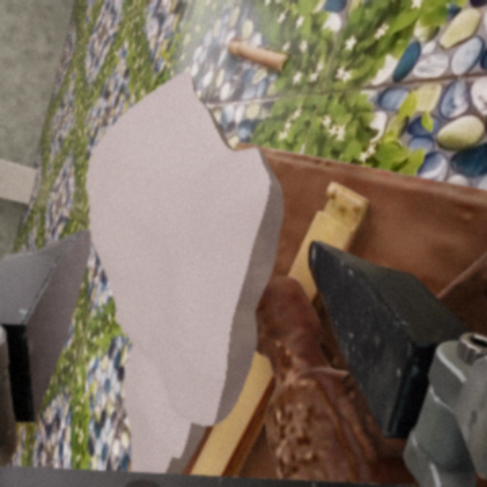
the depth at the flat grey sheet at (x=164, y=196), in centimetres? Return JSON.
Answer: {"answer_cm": 15.9}
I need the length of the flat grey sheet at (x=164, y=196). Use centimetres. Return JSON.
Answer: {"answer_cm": 12.2}
